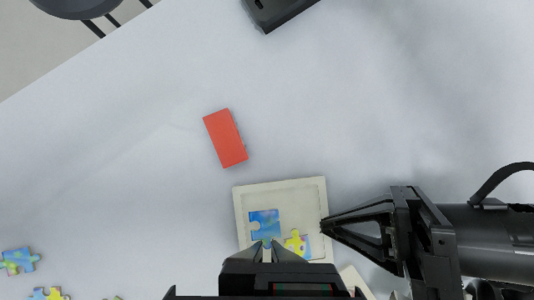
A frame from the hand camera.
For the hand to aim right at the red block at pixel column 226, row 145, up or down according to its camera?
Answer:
up
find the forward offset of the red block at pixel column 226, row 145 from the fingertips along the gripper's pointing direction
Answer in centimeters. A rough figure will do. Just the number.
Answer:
2
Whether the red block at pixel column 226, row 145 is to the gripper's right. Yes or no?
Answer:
no
